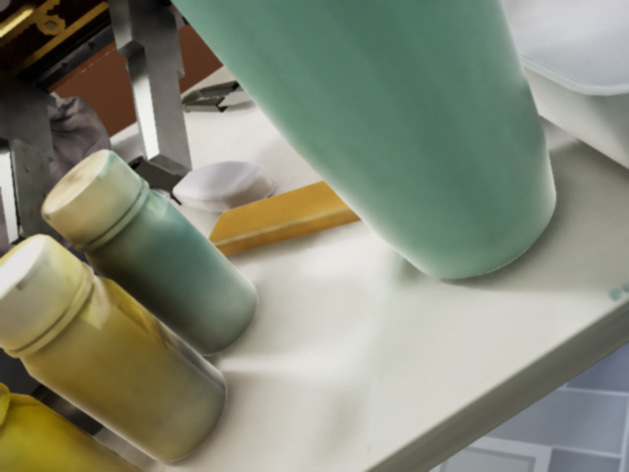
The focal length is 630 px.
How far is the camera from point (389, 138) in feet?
0.462

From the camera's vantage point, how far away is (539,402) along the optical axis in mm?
964

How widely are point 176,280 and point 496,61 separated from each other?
4.86 inches

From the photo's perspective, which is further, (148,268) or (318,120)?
(148,268)

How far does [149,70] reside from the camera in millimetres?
200

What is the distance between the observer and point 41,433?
16.4cm

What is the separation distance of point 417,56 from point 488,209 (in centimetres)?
4.8

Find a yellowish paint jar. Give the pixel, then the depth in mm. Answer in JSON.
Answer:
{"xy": [156, 405], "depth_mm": 189}

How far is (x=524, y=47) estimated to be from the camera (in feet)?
0.612

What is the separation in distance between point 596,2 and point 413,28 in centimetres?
8.9

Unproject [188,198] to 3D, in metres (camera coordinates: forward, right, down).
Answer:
(0.318, -0.064, -0.019)

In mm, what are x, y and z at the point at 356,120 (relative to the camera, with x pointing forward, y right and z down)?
(138, 9, -25)

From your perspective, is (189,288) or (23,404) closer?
(23,404)

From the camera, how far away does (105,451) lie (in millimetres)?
182

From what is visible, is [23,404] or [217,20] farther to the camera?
[23,404]

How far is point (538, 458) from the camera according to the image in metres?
0.906

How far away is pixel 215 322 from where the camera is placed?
0.727 feet

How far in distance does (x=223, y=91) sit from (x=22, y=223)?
23.0 centimetres
